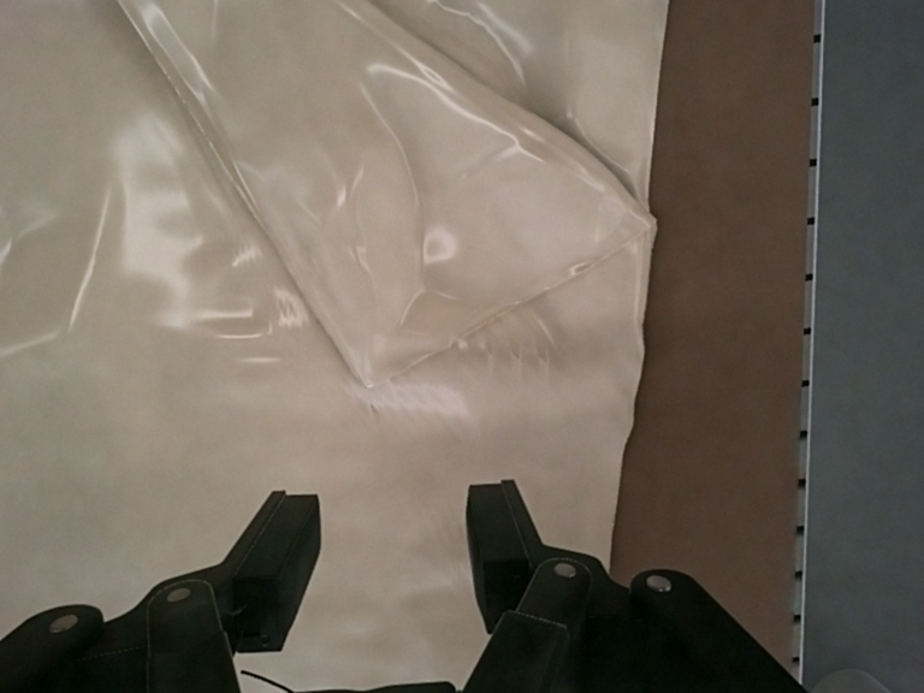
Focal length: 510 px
Prompt: Compute the lateral displacement of the surface at [224, 130] from the center of the fingertips. In centimeters, please. No need to be exact. Format: JSON Use signs: + is right.
Response: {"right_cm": -11}

Prompt: Compute the lateral displacement of the surface at [3, 448] from the center of the fingertips. In centimeters, please. No need to be exact. Format: JSON Count right as positive.
Response: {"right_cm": -26}

Prompt: Compute the lateral displacement of the surface at [360, 533] from the center of the fingertips. In centimeters, please. No need to be exact. Format: JSON Use signs: + is right.
Response: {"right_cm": -4}

Prompt: How far off is the surface at [360, 533] from whoever took this picture (centimeters)? No need to be exact. Format: JSON
Response: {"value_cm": 37}

Prompt: Measure how far the surface at [224, 130] sits above or below the gripper's centerline in the wrist view. In centimeters, please. No need to be exact. Format: JSON Count up as positive.
Response: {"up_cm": 16}

Prompt: Would moving the gripper 10 cm in its pointing direction leave it still before the surface at [3, 448]? Format: JSON
Response: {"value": true}

